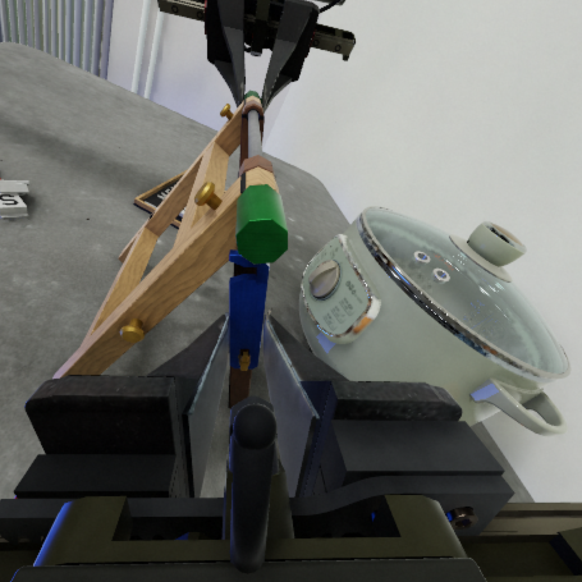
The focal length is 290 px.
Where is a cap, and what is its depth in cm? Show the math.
Position in the image: (252, 233)
Endpoints: (236, 224), (286, 224)
Apparent size = 286 - 236 = 50 px
Actual size ≈ 1.4 cm
Depth = focal length * actual size / apparent size = 290 * 1.4 / 50 = 8.1 cm
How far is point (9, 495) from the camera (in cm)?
15.4
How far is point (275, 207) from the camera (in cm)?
8.7
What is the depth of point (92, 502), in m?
0.038
